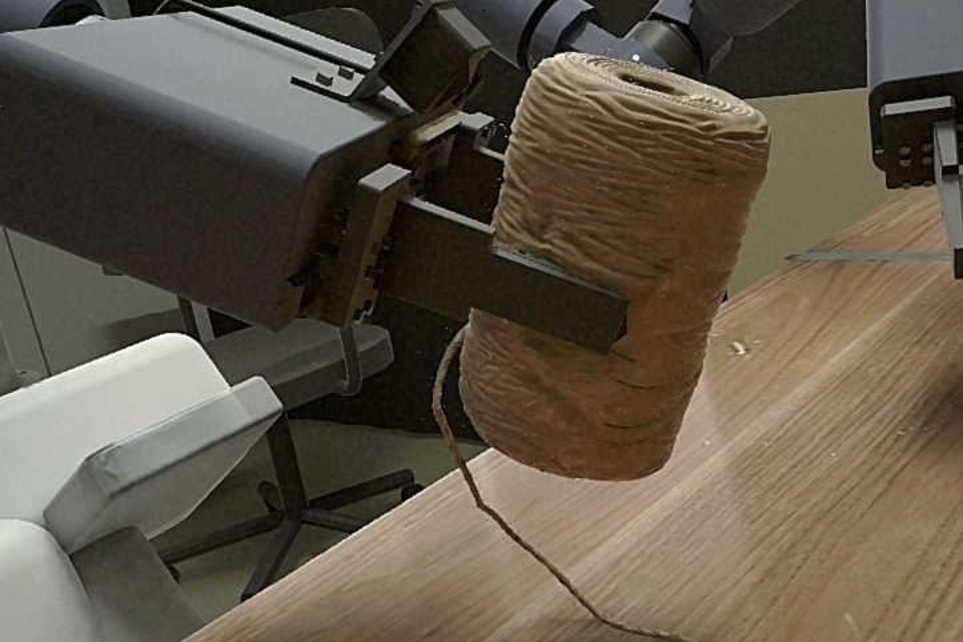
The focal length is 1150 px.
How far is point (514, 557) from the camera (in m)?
0.438
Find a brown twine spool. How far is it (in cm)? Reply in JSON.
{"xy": [650, 215], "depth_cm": 28.8}
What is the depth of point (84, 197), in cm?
27.5
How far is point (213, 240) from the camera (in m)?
0.272
